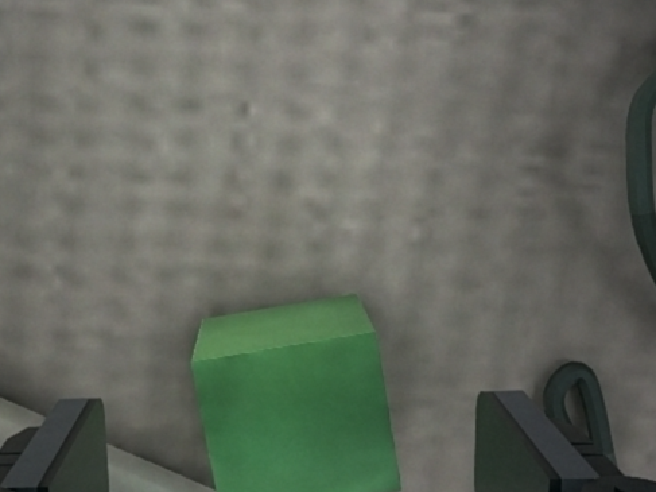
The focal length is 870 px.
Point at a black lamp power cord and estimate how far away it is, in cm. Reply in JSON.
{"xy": [635, 163], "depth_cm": 17.0}
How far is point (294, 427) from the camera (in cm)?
17.0
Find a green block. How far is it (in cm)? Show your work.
Position in the image: (303, 376)
Endpoints: (202, 421), (385, 391)
Apparent size = √((385 − 202)² + (421 − 391)²) = 185 px
Actual size ≈ 3.6 cm
Distance from the camera = focal length × actual size / apparent size = 870 × 3.6 / 185 = 16.9 cm
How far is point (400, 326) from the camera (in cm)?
20.0
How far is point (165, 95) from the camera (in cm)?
19.0
